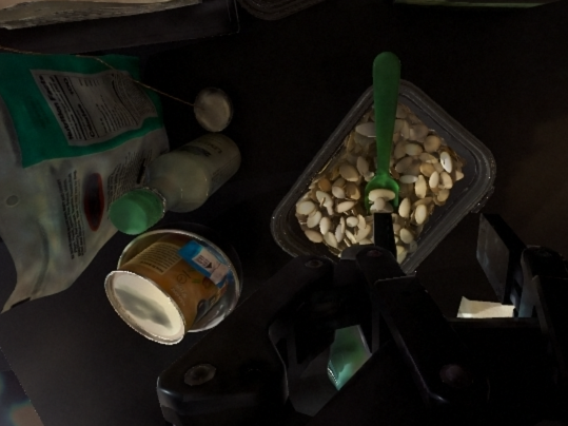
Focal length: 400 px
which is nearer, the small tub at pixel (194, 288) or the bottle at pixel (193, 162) The bottle.
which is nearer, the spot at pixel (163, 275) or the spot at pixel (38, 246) The spot at pixel (38, 246).
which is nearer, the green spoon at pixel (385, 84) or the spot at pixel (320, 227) The green spoon at pixel (385, 84).
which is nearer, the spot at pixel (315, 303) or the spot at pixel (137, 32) The spot at pixel (315, 303).
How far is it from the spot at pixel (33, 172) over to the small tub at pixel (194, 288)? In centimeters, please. 16.3 centimeters.
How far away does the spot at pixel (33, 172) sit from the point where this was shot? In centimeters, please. 26.2 centimeters.
